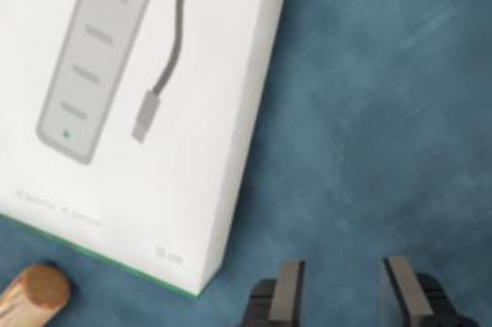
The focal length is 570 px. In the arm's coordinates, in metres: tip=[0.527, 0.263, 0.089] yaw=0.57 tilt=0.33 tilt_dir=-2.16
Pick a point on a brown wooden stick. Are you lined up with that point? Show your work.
Brown wooden stick: at (30, 304)
Where the gripper would land: (395, 190)
Gap right in the picture ≈ -0.170 m
Gap up in the picture ≈ -0.062 m
Picture right, in the arm's axes = (cos(yaw), sin(yaw)) = (cos(0.57), sin(0.57)) = (0.842, 0.540)
Picture up, in the arm's axes = (-sin(yaw), cos(yaw)) = (-0.540, 0.842)
Move = gap right · picture right + gap up · picture up = -0.170 · (0.842, 0.540) + (-0.062) · (-0.540, 0.842) = (-0.110, -0.144) m
Goal = tip + move = (0.527, 0.263) + (-0.110, -0.144) = (0.417, 0.119) m
Distance to move = √((-0.110)² + (-0.144)²) = 0.181 m
Lined up (within 0.02 m)? 0.181 ≥ 0.02, so no
